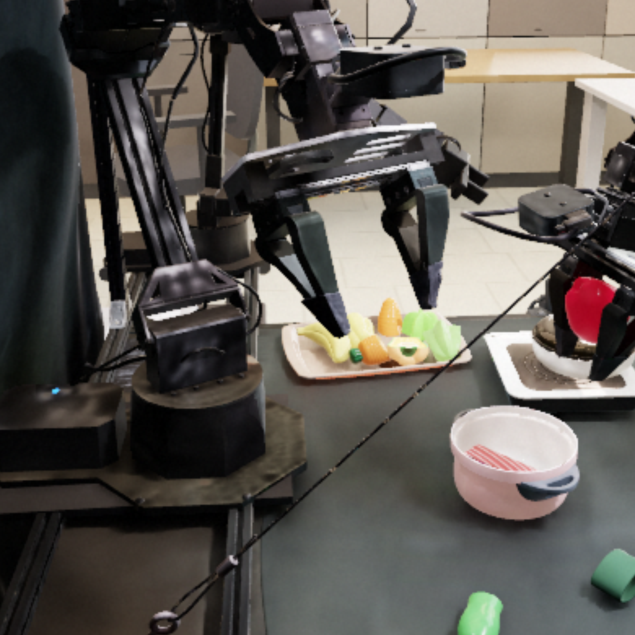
(1) Say the depth of the pink pot at (543, 453).
A: 15.9 inches B: 33.5 inches
Solution: B
(2) Can you tell if the spot at pixel (546, 396) is closer to the camera than the spot at pixel (157, 528)?
A: No B: Yes
Solution: A
(3) What's the 3D distance the red apple at (585, 323) to the green vegetable at (476, 624)?
A: 10.3 inches B: 4.9 inches
Solution: A
(4) Roughly how far is the spot at pixel (450, 510) from the pink pot at (543, 453) in the actual scene?
A: 2.4 inches B: 4.6 inches
Solution: B
(5) Calculate the distance from the spot at pixel (48, 476) to the spot at pixel (378, 168).
A: 8.1 inches B: 12.1 inches C: 18.1 inches
Solution: C
